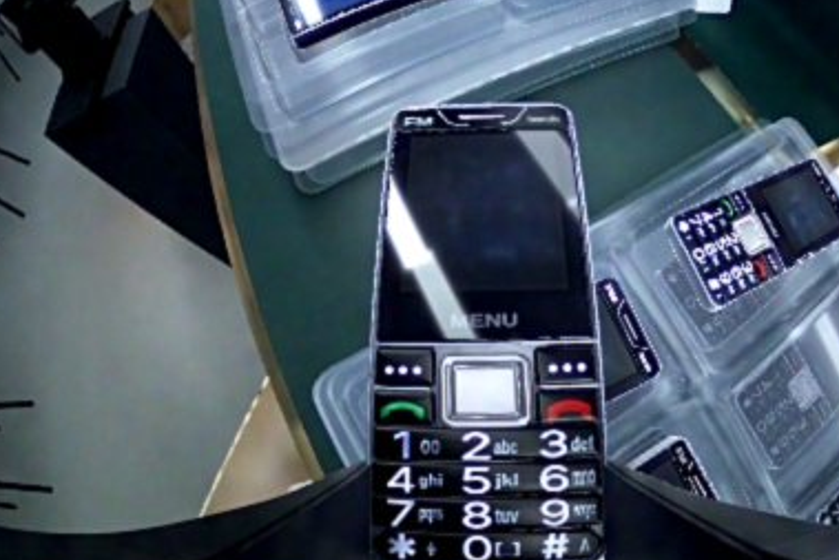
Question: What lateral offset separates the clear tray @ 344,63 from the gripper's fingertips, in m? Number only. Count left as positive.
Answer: 0.068

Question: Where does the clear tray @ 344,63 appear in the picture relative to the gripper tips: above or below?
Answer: Above.

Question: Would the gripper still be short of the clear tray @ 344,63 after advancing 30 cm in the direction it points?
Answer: Nope.

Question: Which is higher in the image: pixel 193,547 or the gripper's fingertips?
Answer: The gripper's fingertips.

